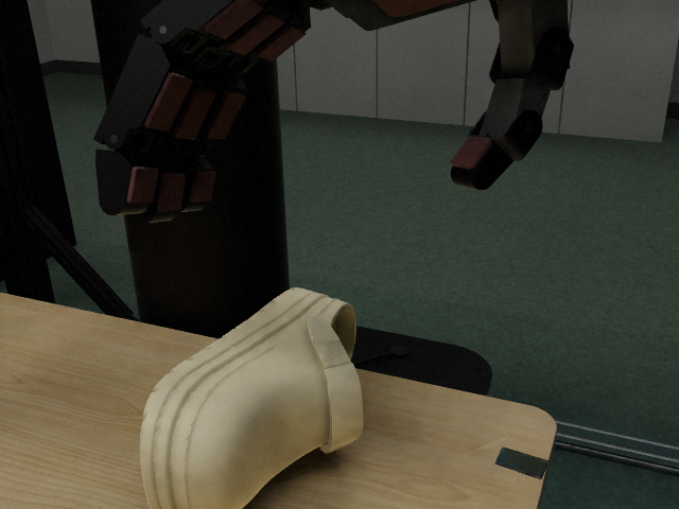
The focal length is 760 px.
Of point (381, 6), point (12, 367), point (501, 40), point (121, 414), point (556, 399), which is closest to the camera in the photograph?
point (381, 6)

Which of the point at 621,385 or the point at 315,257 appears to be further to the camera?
the point at 315,257

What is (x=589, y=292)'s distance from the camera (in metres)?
2.151

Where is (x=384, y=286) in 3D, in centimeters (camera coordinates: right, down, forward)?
(13.0, 9.4, 220.7)

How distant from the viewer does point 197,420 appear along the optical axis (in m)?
0.454

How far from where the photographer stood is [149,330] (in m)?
0.756

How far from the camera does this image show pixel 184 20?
35.6cm

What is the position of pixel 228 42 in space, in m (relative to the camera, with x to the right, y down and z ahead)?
(-0.057, -0.108, 0.390)

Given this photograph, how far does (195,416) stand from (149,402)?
1.24 inches

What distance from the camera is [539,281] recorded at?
221.6cm

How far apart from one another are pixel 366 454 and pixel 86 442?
8.70 inches

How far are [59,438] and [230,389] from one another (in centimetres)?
20.8

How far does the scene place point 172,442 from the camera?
0.447 metres

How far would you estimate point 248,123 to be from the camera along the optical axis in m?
0.711

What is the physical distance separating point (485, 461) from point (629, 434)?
3.662ft

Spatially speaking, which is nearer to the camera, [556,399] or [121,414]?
[121,414]

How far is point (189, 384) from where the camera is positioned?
0.478 m
